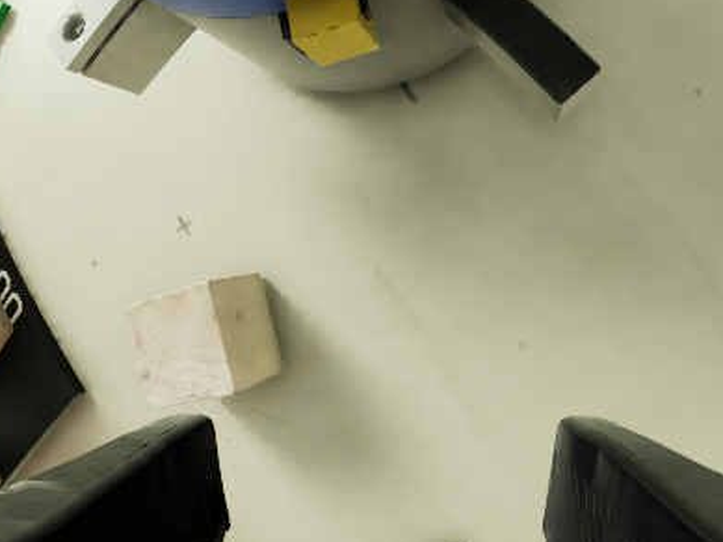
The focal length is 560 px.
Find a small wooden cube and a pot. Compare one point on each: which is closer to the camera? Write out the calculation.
Small wooden cube: pixel (201, 325), depth ≈ 17.5 cm
Pot: pixel (460, 10), depth ≈ 13.4 cm
Comparison: 13.4 < 17.5
Answer: pot
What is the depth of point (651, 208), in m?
0.179
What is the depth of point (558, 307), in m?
0.190
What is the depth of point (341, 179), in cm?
20.1
